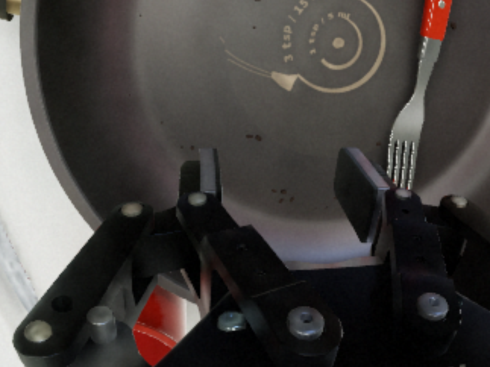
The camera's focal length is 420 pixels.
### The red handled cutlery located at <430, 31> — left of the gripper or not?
No

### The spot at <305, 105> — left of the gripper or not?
No

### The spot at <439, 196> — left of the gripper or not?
No

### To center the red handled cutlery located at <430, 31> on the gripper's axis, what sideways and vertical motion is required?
Right by 9.6 centimeters, up by 5.3 centimeters

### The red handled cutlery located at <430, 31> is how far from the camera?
20.2 centimeters

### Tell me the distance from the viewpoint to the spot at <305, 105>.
22.9 centimeters

